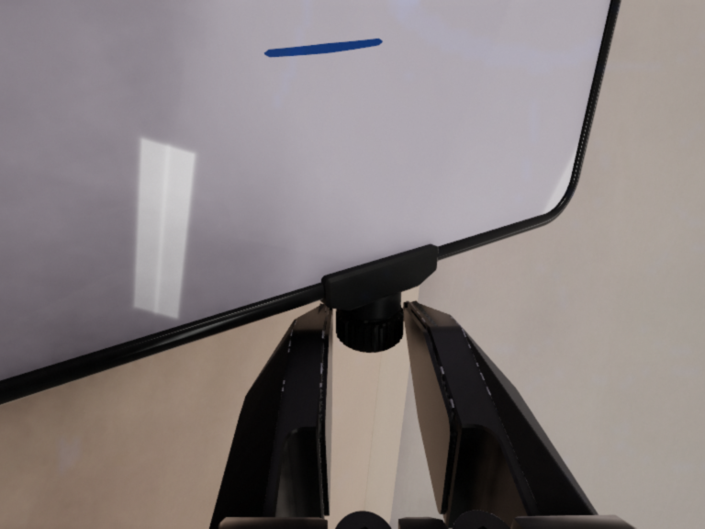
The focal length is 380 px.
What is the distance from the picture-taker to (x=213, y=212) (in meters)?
0.064

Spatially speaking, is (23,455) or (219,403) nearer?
(23,455)

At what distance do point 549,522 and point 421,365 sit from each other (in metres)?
0.053

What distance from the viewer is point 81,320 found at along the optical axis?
0.192 feet

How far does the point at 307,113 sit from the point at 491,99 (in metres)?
0.049

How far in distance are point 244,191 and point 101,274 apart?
0.027 m

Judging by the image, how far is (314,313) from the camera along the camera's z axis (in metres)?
0.098

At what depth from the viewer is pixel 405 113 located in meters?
0.080

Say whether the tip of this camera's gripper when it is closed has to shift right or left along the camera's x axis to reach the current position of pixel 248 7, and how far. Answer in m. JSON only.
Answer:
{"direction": "left", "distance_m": 0.019}

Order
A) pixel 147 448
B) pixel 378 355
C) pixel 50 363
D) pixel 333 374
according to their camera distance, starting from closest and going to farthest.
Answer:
pixel 50 363, pixel 147 448, pixel 333 374, pixel 378 355

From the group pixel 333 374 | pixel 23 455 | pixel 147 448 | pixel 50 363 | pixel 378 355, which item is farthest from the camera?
pixel 378 355

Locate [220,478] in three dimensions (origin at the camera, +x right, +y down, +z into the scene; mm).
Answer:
(-62, 100, 175)

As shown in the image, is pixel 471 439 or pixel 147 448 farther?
pixel 147 448

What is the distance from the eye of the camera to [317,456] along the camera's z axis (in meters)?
0.063

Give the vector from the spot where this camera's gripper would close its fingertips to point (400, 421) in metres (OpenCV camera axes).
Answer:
(0.074, 0.245, 0.515)

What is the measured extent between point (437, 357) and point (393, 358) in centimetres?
44.3

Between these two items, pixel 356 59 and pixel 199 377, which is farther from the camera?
pixel 199 377

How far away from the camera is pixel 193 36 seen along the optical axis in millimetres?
54

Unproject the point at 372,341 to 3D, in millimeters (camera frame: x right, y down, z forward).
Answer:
(5, 19, 94)

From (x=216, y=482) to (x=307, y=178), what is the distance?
0.163 m

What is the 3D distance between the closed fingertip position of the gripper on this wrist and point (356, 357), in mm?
247

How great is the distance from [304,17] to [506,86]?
0.055 meters

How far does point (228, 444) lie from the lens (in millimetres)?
176

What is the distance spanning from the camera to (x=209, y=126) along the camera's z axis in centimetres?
5.9

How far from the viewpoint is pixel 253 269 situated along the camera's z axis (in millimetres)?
72

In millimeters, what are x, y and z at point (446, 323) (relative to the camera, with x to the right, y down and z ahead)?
(21, 13, 85)

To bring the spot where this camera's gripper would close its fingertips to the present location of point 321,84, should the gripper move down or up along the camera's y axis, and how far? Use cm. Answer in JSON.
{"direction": "up", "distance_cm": 4.5}
